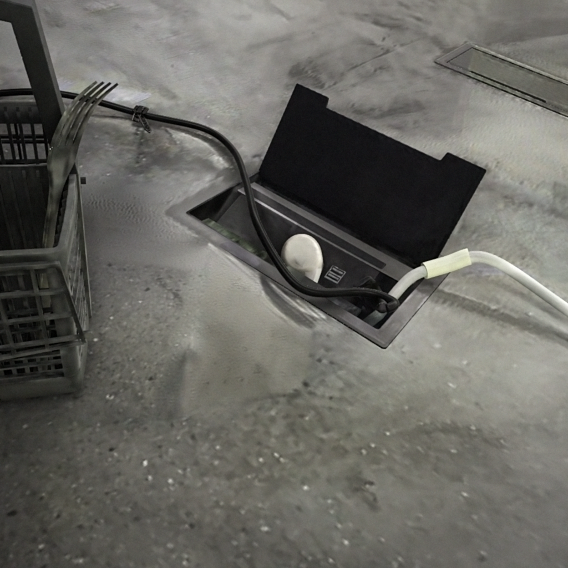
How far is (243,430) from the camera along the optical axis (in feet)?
1.135

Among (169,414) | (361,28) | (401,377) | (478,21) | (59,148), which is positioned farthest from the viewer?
(478,21)

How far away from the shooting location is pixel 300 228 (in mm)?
514

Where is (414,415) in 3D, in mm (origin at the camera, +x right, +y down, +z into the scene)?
(88, 89, 373)

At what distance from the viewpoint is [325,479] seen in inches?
13.01

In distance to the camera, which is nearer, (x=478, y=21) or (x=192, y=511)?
(x=192, y=511)

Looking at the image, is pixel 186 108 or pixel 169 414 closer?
pixel 169 414

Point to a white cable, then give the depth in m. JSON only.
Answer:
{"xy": [551, 299], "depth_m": 0.450}

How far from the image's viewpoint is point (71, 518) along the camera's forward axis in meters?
0.293

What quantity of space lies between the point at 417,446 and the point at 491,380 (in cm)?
8.9

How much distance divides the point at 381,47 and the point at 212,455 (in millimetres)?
740

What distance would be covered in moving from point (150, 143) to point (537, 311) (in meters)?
0.401

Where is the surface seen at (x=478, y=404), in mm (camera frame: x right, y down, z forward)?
(137, 85, 388)

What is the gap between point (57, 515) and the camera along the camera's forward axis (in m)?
0.293

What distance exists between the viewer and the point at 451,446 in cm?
36.0

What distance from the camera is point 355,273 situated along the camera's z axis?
1.599 feet

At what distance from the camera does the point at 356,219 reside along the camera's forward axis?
521 mm

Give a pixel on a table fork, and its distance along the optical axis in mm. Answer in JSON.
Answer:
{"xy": [62, 146], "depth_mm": 288}

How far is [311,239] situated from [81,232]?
0.696 feet
